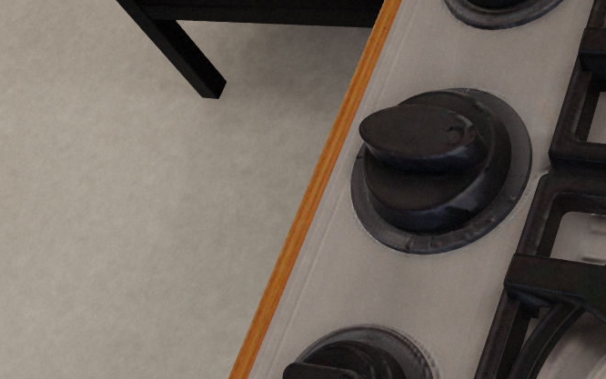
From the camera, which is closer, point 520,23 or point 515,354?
point 515,354

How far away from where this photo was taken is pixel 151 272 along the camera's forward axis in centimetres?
109.8

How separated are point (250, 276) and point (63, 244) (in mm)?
255

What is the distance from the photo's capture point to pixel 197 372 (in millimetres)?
1006

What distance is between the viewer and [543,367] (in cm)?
27.6

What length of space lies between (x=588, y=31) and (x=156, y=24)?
2.715 feet

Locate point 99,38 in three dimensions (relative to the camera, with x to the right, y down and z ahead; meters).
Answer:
(-0.255, -0.190, 1.338)

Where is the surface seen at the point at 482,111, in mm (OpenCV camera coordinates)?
(54, -24, 313)

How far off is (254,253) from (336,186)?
0.718 metres

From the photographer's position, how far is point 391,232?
12.50 inches

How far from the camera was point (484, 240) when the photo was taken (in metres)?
0.304

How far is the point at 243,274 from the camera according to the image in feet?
3.423

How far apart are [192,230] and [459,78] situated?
0.785 meters

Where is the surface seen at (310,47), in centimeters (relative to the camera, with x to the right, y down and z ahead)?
(0.9, -15.7, 116.6)

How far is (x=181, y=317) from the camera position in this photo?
1.049m

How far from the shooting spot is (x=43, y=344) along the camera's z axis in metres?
1.112

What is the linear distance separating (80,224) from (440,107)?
90.9cm

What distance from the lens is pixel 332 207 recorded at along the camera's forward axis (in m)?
0.335

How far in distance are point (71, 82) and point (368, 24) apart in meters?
0.513
